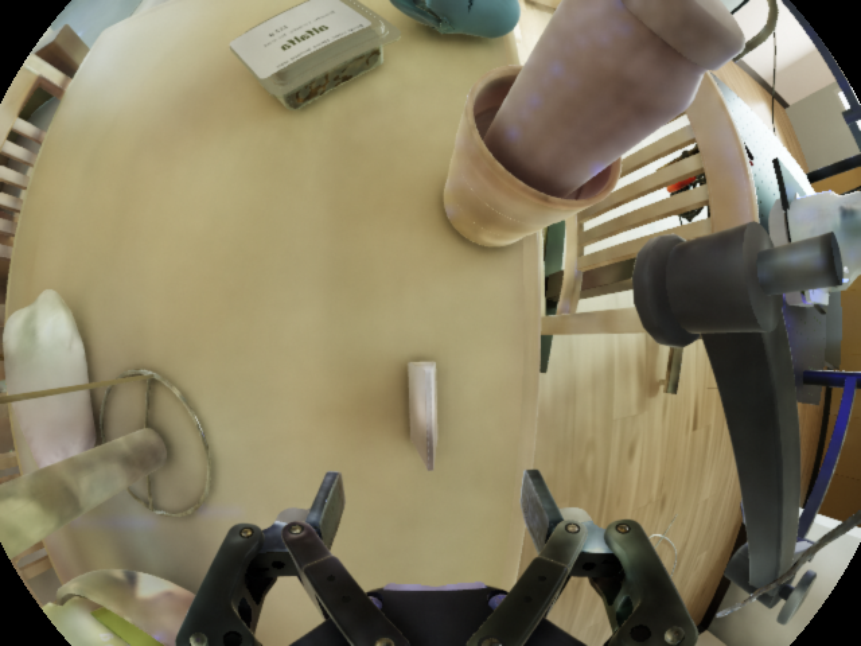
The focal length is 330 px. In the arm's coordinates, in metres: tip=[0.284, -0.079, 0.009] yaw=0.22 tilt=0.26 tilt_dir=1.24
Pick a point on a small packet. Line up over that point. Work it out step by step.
Small packet: at (421, 399)
Where the gripper would land: (414, 425)
Error right in the picture ≈ 0.001 m
Error up in the picture ≈ 0.027 m
Picture right, in the arm's axes = (cos(yaw), sin(yaw)) = (cos(0.22), sin(0.22)) = (0.976, 0.218)
Picture up, in the arm's axes = (-sin(yaw), cos(yaw)) = (-0.218, 0.976)
Move = error right × picture right + error up × picture up = 0.001 × (0.976, 0.218) + 0.027 × (-0.218, 0.976) = (-0.005, 0.027) m
Target = tip + move = (0.284, -0.079) + (-0.005, 0.027) = (0.279, -0.052) m
Distance to move = √((-0.005)² + 0.027²) = 0.027 m
Lined up to begin with (within 0.02 m)? 0.027 ≥ 0.02, so no
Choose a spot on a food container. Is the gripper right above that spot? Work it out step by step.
Food container: at (287, 100)
Where the gripper would land: (414, 425)
Error right in the picture ≈ -0.128 m
Error up in the picture ≈ 0.295 m
Picture right, in the arm's axes = (cos(yaw), sin(yaw)) = (cos(0.22), sin(0.22)) = (0.976, 0.218)
Picture up, in the arm's axes = (-sin(yaw), cos(yaw)) = (-0.218, 0.976)
Move = error right × picture right + error up × picture up = -0.128 × (0.976, 0.218) + 0.295 × (-0.218, 0.976) = (-0.189, 0.260) m
Target = tip + move = (0.284, -0.079) + (-0.189, 0.260) = (0.095, 0.181) m
Distance to move = √((-0.189)² + 0.260²) = 0.321 m
Lined up (within 0.02 m)? 0.321 ≥ 0.02, so no
